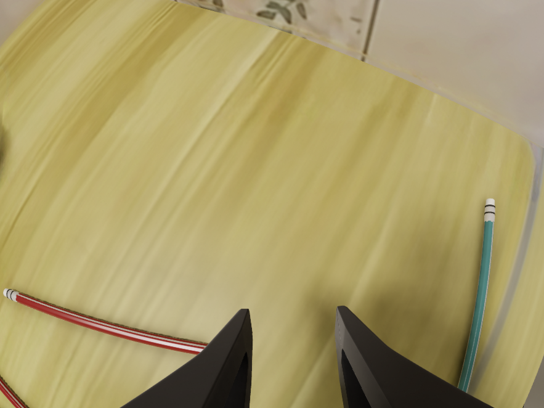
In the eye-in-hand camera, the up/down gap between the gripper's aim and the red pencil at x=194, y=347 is 2.6 in down.
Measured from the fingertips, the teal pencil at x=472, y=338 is 5.5 in away.
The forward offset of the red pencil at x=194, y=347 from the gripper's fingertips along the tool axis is 1.7 in.
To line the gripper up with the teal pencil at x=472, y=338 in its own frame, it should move 4.4 in to the right and 2.8 in down.
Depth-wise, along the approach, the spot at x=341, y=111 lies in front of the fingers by 6.0 in.
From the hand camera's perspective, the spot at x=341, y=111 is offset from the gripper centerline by 1.9 in up.
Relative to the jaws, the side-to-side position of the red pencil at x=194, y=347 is 2.2 in to the left.
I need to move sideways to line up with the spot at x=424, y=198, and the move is 3.5 in to the right.
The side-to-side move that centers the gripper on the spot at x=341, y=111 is 1.5 in to the right.
